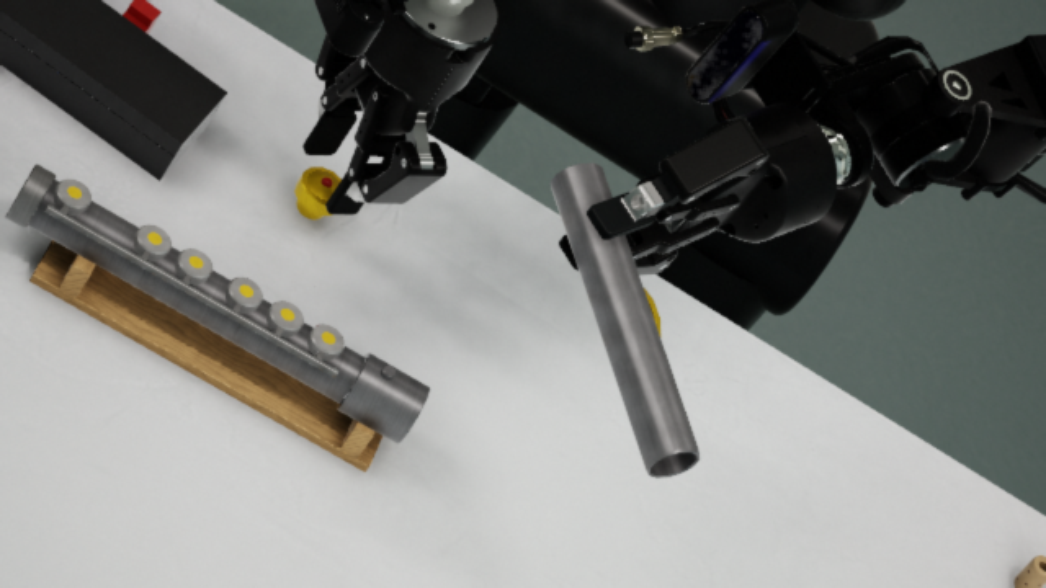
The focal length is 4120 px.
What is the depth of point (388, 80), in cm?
243.9
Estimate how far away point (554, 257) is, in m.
2.648
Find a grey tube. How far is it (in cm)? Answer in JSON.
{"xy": [633, 350], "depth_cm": 231.0}
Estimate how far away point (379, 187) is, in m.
2.475
